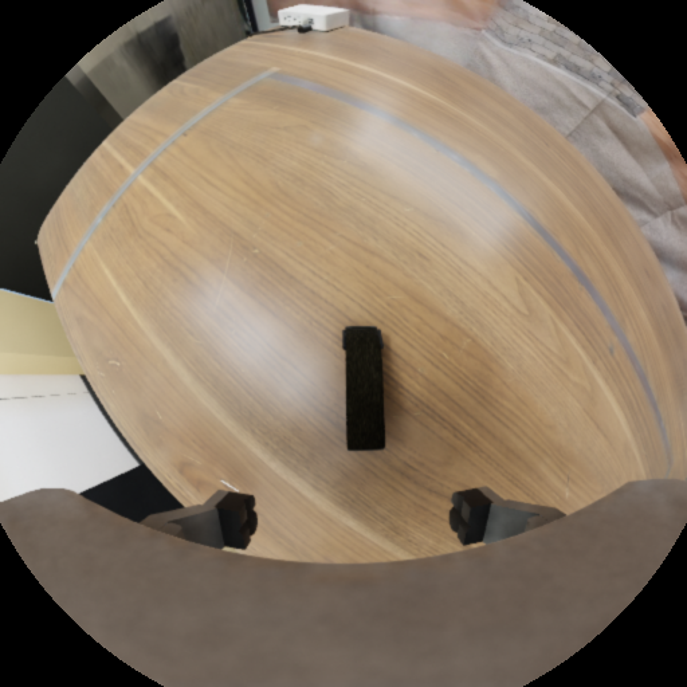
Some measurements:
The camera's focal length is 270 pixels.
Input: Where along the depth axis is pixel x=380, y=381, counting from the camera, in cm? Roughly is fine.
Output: 17 centimeters
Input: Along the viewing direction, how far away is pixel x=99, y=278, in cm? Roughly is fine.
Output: 22 centimeters
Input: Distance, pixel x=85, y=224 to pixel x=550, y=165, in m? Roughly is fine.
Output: 0.66 meters
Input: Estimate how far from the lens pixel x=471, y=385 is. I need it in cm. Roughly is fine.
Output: 21 centimeters
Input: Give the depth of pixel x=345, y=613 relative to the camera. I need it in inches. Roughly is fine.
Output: 1 inch
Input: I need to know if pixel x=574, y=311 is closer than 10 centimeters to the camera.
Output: No
